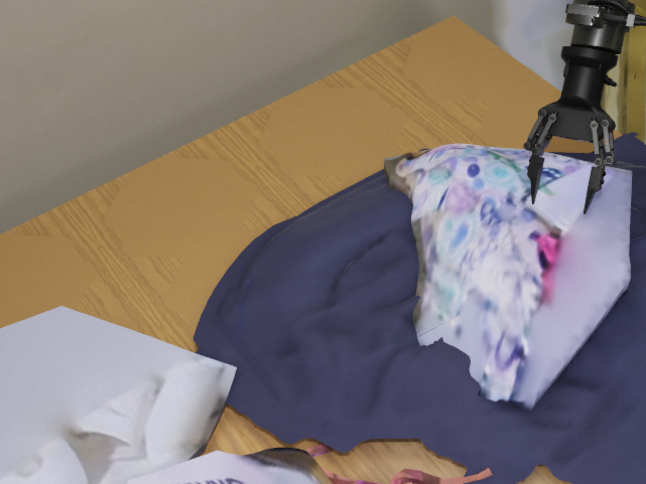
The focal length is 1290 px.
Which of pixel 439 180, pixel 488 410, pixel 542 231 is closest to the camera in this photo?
pixel 488 410

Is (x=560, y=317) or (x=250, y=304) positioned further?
(x=250, y=304)

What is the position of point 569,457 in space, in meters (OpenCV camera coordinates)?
(0.289, 0.253, 1.529)

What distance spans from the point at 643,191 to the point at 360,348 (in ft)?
1.572

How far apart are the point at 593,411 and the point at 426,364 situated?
0.204 metres

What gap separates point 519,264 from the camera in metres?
1.618

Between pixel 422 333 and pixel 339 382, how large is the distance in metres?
0.122

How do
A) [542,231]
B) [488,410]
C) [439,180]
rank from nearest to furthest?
[488,410]
[542,231]
[439,180]

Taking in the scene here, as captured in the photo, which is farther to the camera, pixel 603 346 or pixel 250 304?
pixel 250 304

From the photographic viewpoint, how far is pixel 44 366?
1.670 meters

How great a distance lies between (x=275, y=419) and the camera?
1.605 meters

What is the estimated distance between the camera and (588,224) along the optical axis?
5.420 feet

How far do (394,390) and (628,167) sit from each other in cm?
51.1

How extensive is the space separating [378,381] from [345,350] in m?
0.058

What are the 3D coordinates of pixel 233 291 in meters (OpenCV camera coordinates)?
(-0.123, 0.068, 1.768)

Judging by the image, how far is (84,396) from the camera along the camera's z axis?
1632 mm

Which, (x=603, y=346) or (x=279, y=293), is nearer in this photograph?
(x=603, y=346)

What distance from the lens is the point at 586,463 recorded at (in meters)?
1.522

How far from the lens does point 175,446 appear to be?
1589 millimetres

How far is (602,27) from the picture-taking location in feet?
5.065

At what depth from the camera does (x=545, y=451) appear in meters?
1.523

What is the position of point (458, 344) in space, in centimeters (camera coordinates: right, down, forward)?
(16.6, 12.6, 159.5)

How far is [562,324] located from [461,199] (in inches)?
9.74
